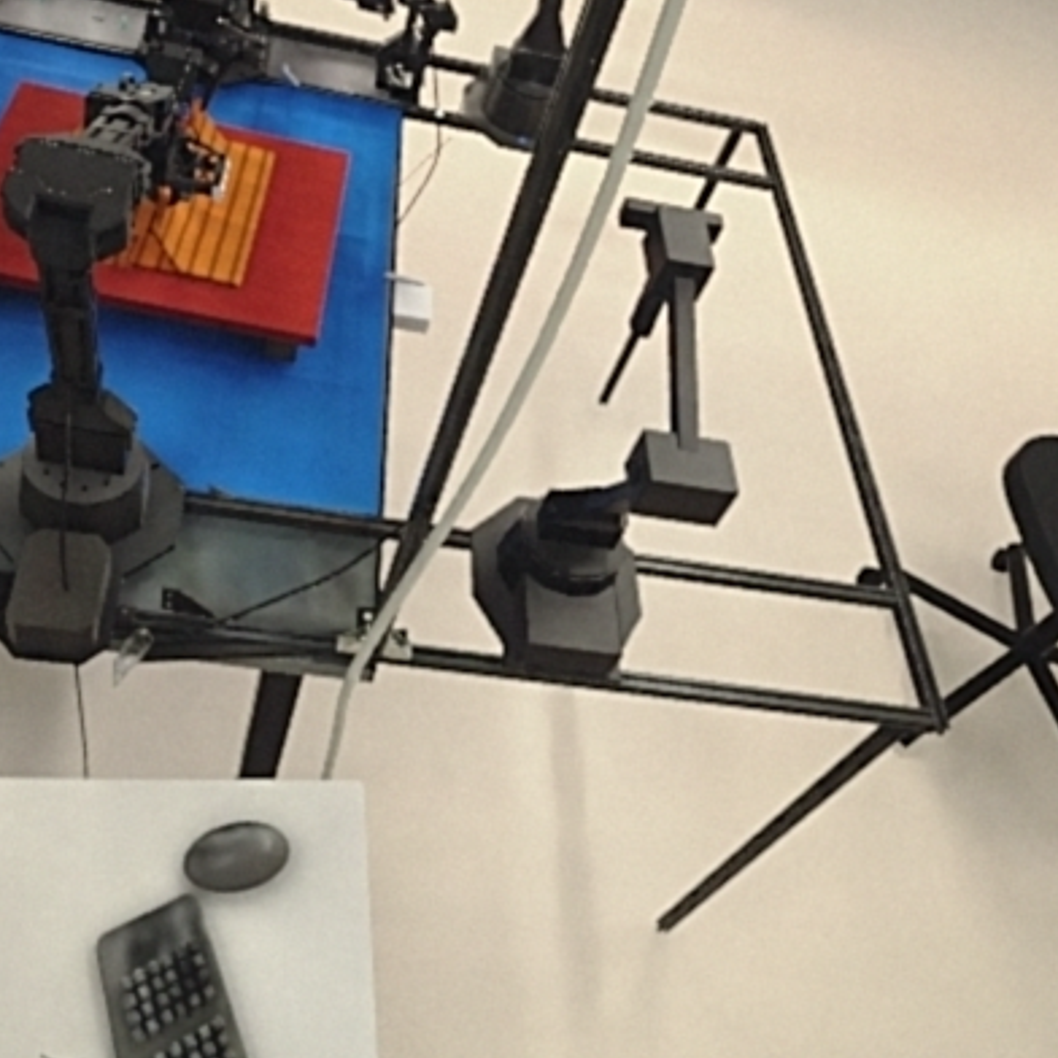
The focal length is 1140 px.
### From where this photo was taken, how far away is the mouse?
Depth: 41.1 inches.

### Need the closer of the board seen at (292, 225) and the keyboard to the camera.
It looks like the keyboard is nearer.

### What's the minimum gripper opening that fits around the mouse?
I'd put it at 2.5 inches.

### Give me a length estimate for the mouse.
I'd put the mouse at 3.8 inches.

